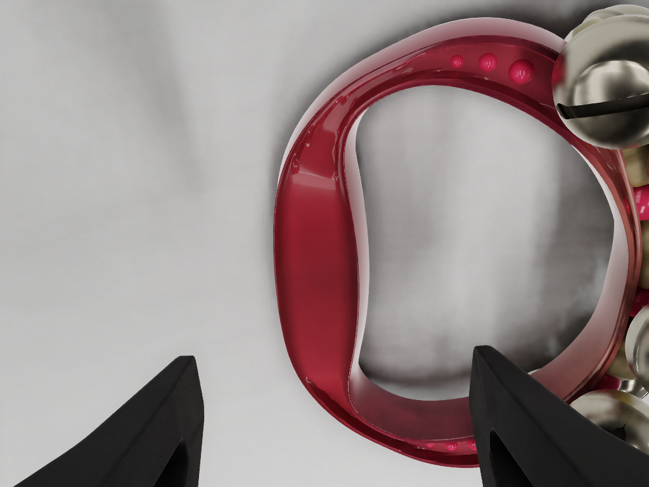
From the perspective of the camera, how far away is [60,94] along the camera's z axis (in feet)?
0.412

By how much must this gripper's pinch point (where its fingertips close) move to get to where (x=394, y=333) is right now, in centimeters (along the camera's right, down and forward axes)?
(1.5, -0.2, 4.0)

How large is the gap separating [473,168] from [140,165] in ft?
0.227

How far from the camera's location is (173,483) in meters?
0.104

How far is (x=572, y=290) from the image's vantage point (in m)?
0.152

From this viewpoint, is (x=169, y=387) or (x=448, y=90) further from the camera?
(x=448, y=90)

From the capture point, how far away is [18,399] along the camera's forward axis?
167 mm

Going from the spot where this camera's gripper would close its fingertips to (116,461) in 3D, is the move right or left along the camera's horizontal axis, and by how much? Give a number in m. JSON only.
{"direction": "left", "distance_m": 0.027}

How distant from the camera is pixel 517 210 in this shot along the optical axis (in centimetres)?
14.0

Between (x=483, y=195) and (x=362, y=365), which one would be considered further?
(x=362, y=365)

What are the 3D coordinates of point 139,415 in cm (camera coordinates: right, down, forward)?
(-2.6, 2.4, 8.9)

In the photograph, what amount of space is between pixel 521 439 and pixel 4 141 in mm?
112

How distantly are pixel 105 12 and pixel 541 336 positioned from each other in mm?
121

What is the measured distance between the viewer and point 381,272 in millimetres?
148

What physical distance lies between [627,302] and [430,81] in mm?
57

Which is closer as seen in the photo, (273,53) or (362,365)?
(273,53)

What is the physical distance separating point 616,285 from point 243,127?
0.079m

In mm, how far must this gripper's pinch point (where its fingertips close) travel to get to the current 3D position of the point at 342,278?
21

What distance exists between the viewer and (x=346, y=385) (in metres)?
0.145

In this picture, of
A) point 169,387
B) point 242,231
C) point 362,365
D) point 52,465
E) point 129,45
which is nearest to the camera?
point 52,465

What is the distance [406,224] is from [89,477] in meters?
0.088

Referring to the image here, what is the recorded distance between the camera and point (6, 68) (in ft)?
0.403

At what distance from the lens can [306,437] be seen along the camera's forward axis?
0.577 feet

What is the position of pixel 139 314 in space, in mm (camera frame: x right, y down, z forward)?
(-44, 17, 153)

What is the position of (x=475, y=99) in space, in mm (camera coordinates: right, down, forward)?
(30, -28, 127)

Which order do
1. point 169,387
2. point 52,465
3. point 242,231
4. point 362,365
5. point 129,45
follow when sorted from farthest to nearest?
point 362,365
point 242,231
point 129,45
point 169,387
point 52,465

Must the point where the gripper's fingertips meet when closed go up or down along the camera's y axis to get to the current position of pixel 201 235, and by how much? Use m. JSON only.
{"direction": "up", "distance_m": 0.026}
